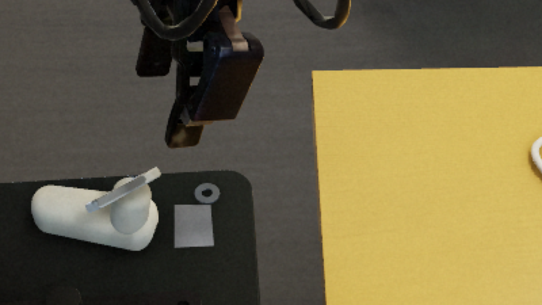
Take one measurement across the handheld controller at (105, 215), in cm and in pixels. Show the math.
Real span: about 9.2 cm
Edges: (37, 227), (155, 207)
Span in the image = sqrt((155 - 37)^2 + (227 - 207)^2) = 120 px
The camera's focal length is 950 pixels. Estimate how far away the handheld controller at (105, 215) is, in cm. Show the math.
Distance from the camera = focal length * real span / span in the image = 950 * 9.2 / 120 = 72.8 cm
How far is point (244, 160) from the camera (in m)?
2.097
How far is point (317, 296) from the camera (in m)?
1.854
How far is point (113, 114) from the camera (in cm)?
220.7
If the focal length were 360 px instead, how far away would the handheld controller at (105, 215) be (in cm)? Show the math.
Distance from the camera = focal length * real span / span in the image = 360 * 9.2 / 120 = 27.6 cm
